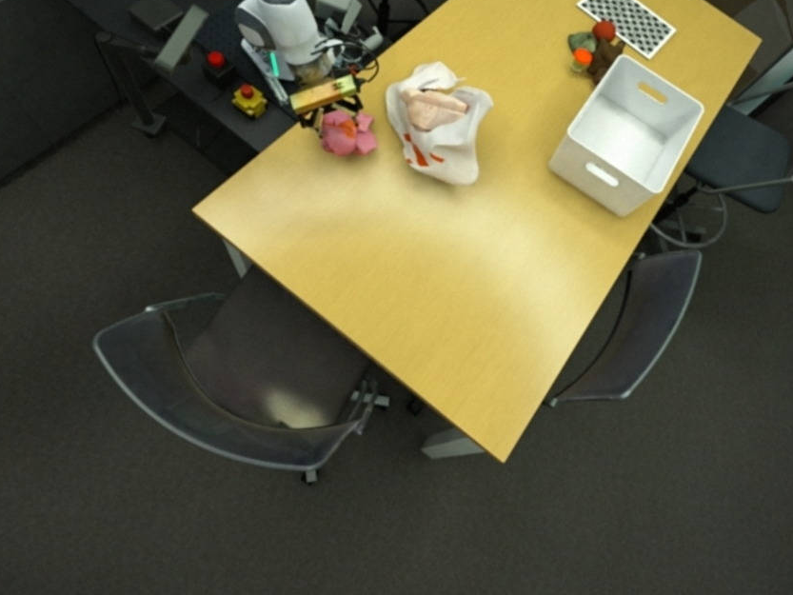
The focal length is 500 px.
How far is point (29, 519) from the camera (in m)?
1.685
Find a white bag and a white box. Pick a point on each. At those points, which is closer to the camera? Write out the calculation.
White bag: pixel (455, 167), depth ≈ 126.3 cm
White box: pixel (612, 150), depth ≈ 150.8 cm
Depths: 126.3 < 150.8
Closer: white bag
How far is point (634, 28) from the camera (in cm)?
174.8
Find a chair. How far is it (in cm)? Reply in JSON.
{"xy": [277, 399], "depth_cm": 126.1}
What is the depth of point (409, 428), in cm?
204.2
